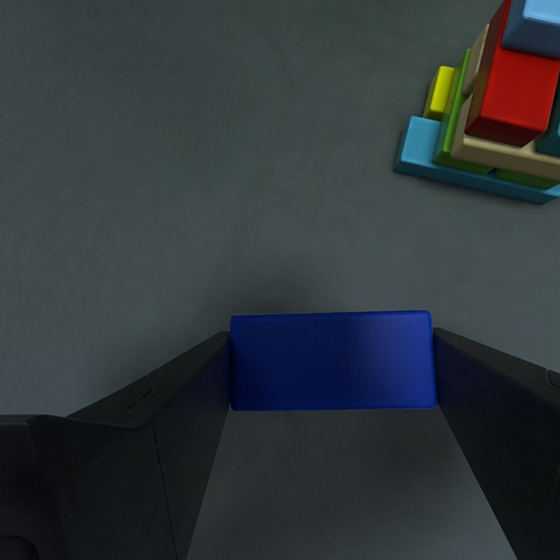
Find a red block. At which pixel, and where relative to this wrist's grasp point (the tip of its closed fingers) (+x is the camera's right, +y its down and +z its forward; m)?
(509, 94), offset (0.078, -0.093, 0.034)

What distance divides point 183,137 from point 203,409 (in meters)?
0.182

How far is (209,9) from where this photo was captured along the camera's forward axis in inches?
8.77

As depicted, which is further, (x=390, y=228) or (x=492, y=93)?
(x=390, y=228)

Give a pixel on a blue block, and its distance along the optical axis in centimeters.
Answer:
(285, 345), 9.9 centimeters

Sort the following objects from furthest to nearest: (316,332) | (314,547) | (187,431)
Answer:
(314,547) → (316,332) → (187,431)

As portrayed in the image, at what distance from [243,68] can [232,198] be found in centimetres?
8.1

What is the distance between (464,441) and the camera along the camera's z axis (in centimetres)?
8.5

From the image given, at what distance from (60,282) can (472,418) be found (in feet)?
0.708

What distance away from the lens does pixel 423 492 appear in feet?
0.624

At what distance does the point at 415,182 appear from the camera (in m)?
0.206

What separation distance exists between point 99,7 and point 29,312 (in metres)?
0.192

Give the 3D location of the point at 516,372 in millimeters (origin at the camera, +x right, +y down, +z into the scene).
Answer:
(46, 18, 71)

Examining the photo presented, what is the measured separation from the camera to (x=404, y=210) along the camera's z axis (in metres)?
0.205

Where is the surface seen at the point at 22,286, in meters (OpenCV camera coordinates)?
(-0.150, 0.004, 0.211)

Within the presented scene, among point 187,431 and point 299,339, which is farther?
point 299,339

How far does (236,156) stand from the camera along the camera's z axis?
21.3 cm

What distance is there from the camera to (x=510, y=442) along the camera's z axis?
0.069 m

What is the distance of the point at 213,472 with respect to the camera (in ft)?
0.644
